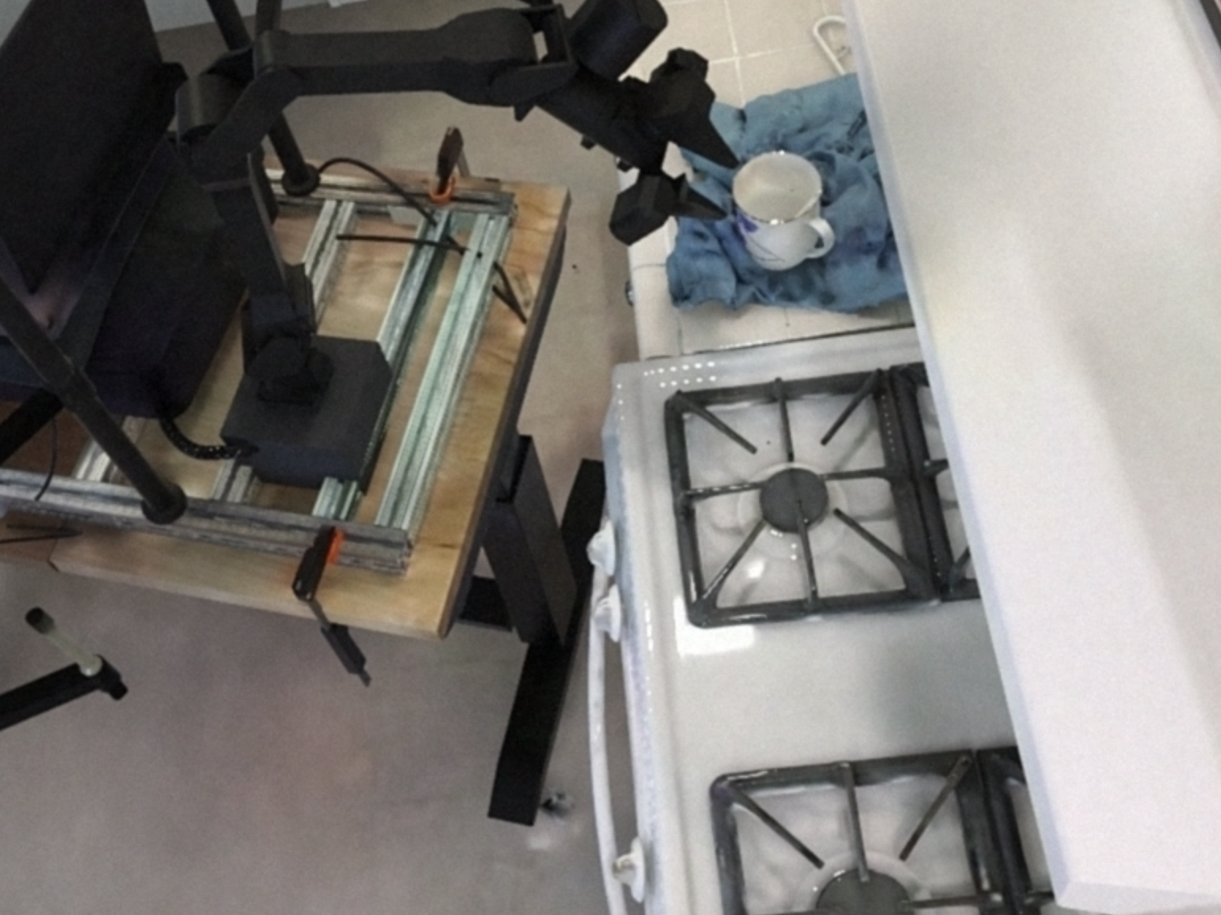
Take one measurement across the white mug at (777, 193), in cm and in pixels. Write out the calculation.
Physical span ≈ 11.9 cm
Endpoints: (768, 153), (793, 265)
Apparent span = sqrt((793 - 768)^2 + (265 - 153)^2) = 115 px
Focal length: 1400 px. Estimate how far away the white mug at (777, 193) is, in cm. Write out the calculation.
Distance from the camera = focal length * physical span / apparent span = 1400 * 11.9 / 115 = 144.9 cm
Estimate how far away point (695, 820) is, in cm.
120.7
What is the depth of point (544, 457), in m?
2.494
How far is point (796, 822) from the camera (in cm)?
122.1
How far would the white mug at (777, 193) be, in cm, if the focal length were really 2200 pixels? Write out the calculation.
Distance from the camera = focal length * physical span / apparent span = 2200 * 11.9 / 115 = 227.7 cm
